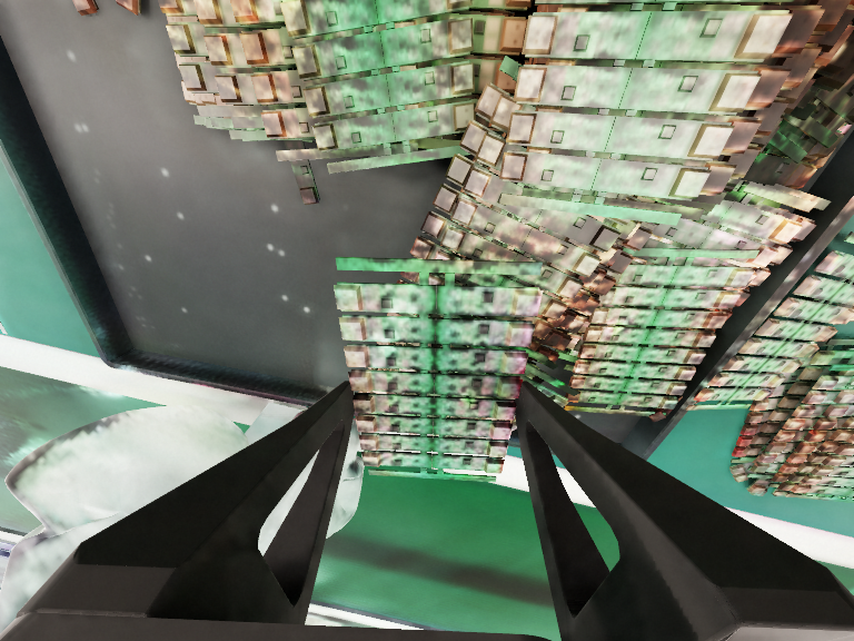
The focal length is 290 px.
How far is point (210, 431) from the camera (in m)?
0.208
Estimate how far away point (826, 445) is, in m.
0.186
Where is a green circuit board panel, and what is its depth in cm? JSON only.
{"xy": [506, 305], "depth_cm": 9.3}
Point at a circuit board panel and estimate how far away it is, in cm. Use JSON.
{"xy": [413, 124], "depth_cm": 11.7}
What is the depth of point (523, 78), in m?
0.094
